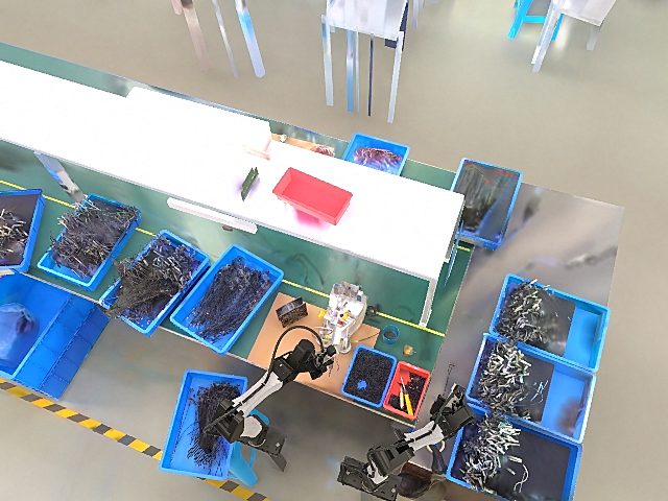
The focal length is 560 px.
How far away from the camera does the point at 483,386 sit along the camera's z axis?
6.886 ft

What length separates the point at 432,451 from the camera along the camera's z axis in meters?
2.103

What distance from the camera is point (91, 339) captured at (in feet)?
10.305

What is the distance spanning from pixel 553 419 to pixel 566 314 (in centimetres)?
41.8

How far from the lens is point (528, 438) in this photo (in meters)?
2.046

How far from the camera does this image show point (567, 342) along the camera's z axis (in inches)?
90.54

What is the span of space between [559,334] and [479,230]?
55.9 cm

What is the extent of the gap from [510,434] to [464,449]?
0.206 metres

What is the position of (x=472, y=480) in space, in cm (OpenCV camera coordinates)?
(48.0, 79.9, 195.7)

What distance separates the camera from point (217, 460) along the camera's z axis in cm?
240.3

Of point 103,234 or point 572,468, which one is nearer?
point 572,468

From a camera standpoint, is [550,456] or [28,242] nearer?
[550,456]

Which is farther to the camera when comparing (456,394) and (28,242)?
(28,242)

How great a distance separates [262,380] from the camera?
1.863m

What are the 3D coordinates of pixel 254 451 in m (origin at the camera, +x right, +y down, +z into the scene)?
(-0.384, 0.966, 2.709)

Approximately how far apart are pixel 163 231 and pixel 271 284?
1.849 feet

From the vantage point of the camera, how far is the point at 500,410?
208.3cm
